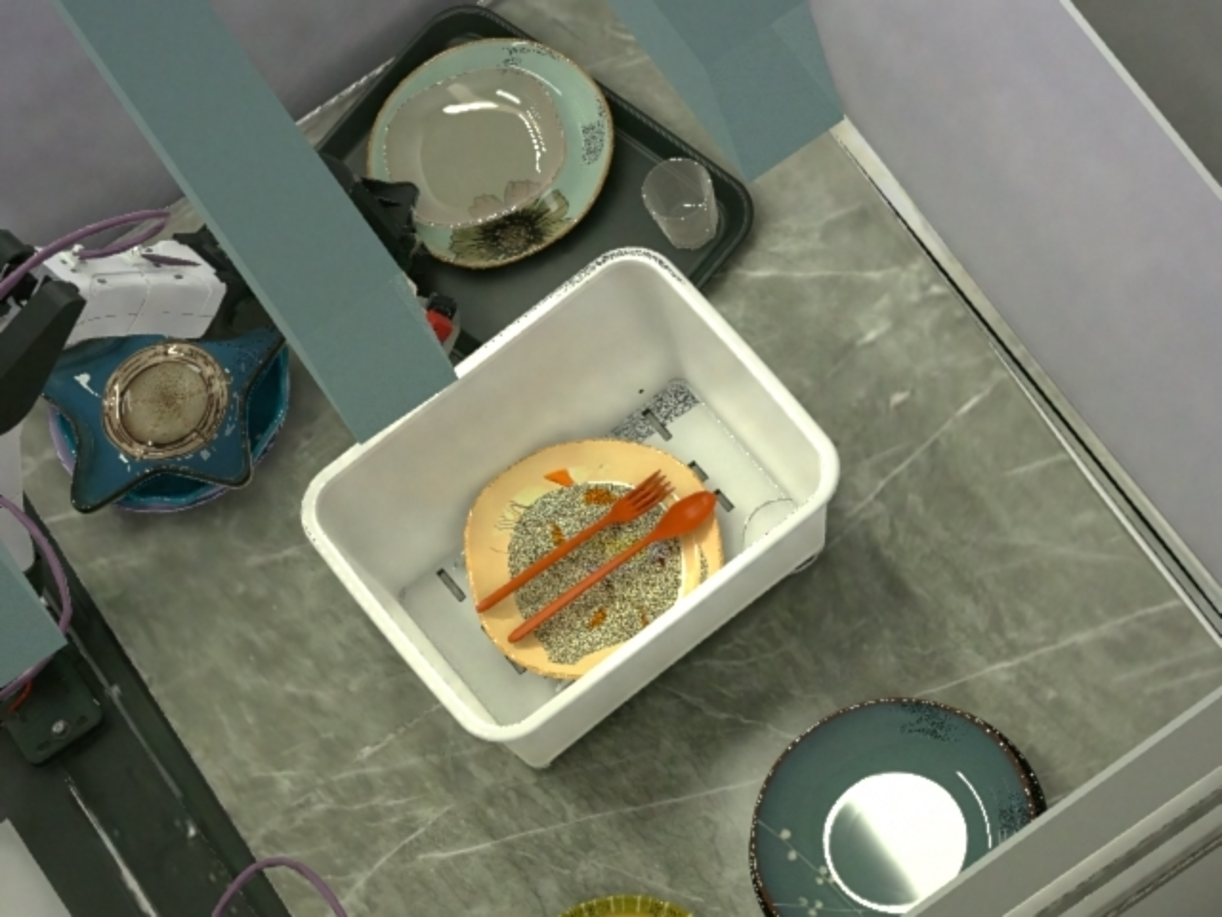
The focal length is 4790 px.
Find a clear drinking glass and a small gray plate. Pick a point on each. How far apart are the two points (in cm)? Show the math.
Clear drinking glass: pixel (692, 211), depth: about 387.1 cm
Small gray plate: pixel (472, 132), depth: about 392.5 cm
Offset in the image plane: about 19.1 cm
Depth offset = 392.5 - 387.1 = 5.4 cm
Distance = sqrt(offset in the image plane^2 + depth offset^2) = sqrt(19.1^2 + 5.4^2) = 19.8 cm
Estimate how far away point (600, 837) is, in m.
3.678
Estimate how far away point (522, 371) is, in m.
3.703
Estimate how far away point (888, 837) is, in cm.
360.2
